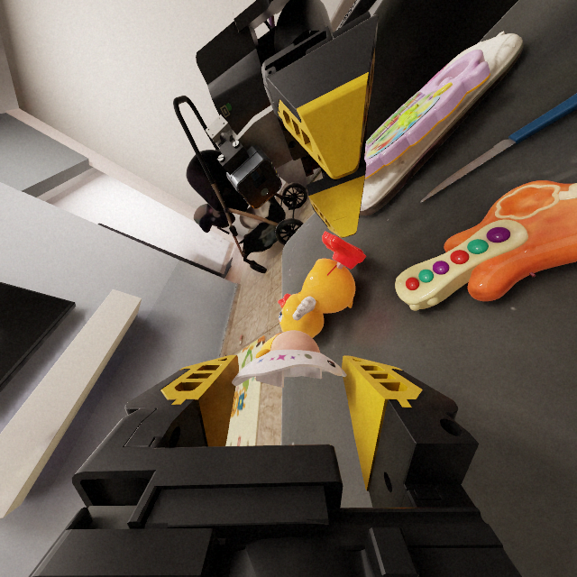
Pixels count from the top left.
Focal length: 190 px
Less than 0.15 m between the lens and the lilac toy piano located at (389, 150)?
=> No
Less than 0.1 m between the lens and the yellow toy duck located at (329, 289)?
=> No
Less than 0.4 m between the lens and the blue handled knife located at (571, 104)?
=> Yes
Less than 0.3 m between the lens and pixel (549, 261)?
=> Yes
Less than 0.18 m between the lens and pixel (291, 92)?
=> Yes
Less than 0.08 m between the lens and pixel (513, 549)?
=> No
How far is pixel (488, 172) from where the picture was taken (meters)? Use a full sentence.
=> The depth of pixel (488, 172) is 0.227 m.
